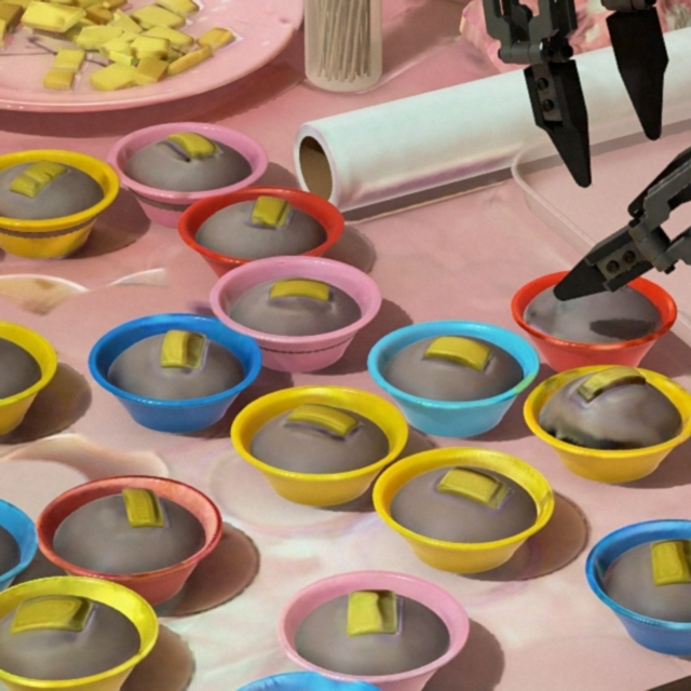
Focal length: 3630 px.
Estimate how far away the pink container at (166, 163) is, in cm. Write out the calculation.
Actual size ≈ 7.9 cm
Endpoints: (107, 163), (268, 163)
Apparent size = 268 - 107 = 161 px
Depth = focal length × actual size / apparent size = 3630 × 7.9 / 161 = 178.1 cm
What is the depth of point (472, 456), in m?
1.561
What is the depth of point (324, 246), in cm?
170.8
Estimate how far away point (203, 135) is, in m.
1.809
